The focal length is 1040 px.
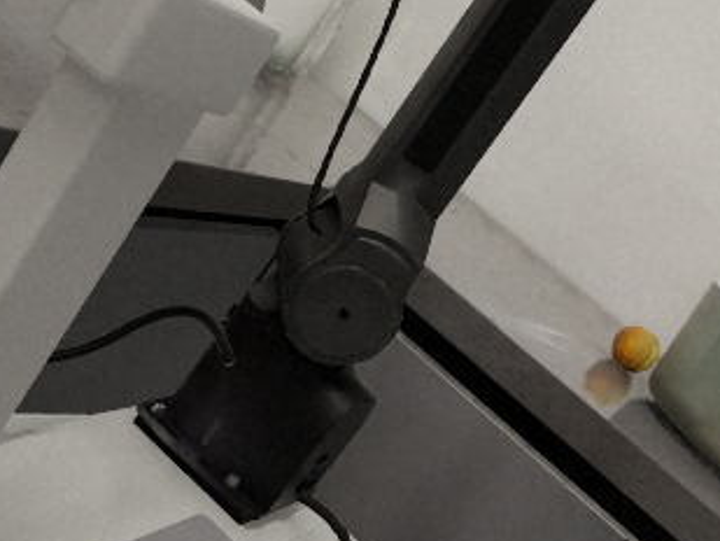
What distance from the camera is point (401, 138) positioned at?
528mm

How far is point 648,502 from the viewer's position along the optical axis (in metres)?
0.85

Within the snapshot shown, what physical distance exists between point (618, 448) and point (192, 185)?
16.27 inches

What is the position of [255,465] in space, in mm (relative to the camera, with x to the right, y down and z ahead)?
(-57, 106, 560)

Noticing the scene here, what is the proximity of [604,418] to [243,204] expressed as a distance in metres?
0.35

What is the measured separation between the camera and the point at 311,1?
1.26 m

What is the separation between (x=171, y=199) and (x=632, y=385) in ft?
1.85

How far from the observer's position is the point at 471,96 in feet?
1.72

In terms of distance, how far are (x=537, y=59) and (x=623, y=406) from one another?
514mm

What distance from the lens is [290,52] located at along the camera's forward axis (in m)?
1.30

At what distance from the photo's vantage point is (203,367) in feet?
1.89

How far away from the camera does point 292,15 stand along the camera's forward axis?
125.8 centimetres

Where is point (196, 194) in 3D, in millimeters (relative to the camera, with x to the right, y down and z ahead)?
(-118, -55, 763)

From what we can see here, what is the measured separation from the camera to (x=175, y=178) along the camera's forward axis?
0.72 metres

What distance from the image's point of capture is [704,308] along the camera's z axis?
3.330 ft

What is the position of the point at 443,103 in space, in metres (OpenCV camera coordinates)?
(0.042, -0.083, 0.523)

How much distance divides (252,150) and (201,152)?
0.12 m
